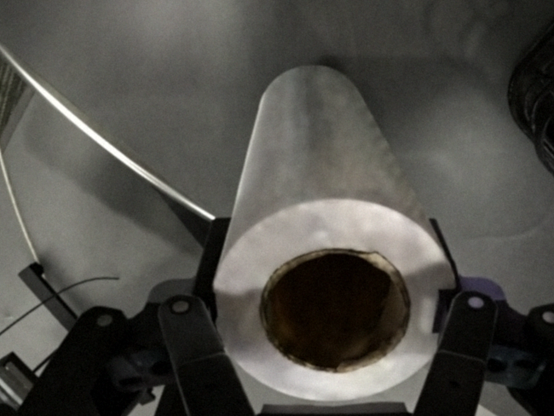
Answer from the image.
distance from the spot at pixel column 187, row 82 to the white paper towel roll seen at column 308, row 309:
0.24 m.
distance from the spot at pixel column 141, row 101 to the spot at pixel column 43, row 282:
1.26 m.
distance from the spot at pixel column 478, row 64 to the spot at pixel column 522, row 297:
0.21 m.
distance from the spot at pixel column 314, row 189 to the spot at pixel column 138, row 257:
1.39 m.
